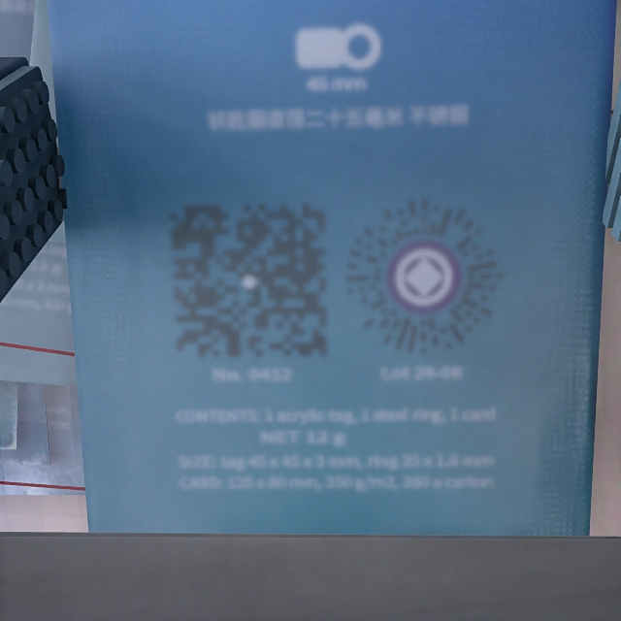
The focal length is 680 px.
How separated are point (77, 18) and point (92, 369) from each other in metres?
0.051

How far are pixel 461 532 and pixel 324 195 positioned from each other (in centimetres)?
5.7

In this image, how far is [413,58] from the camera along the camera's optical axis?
9.7 cm

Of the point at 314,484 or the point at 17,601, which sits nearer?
the point at 17,601

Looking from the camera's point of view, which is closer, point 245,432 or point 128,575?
point 128,575

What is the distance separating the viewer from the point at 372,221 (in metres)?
0.101

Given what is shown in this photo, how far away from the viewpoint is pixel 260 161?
100 mm

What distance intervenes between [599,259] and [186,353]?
0.063 meters

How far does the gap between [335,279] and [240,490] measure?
0.037m

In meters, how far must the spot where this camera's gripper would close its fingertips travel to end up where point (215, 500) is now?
0.063

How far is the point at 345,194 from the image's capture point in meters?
0.100

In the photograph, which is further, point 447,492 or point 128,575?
point 447,492

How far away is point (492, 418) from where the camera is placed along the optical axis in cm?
10.5

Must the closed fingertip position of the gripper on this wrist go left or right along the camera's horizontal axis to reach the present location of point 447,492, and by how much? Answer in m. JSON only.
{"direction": "right", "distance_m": 0.018}

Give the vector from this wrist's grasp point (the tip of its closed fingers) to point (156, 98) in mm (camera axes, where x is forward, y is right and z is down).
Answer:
(-9, -26, 0)

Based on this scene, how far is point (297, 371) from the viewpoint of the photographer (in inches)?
4.13

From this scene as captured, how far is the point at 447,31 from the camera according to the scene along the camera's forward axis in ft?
0.315

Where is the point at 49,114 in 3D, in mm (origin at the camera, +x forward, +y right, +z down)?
(98, -37, -28)

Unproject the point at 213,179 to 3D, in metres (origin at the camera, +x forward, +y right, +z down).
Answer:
(0.101, -0.014, -0.019)

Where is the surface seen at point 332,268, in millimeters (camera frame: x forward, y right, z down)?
(102, 3, -6)

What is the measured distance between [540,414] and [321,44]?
0.064 metres

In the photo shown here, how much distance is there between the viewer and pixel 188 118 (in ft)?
0.326

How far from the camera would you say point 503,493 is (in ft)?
0.351

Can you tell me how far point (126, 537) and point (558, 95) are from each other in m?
0.092
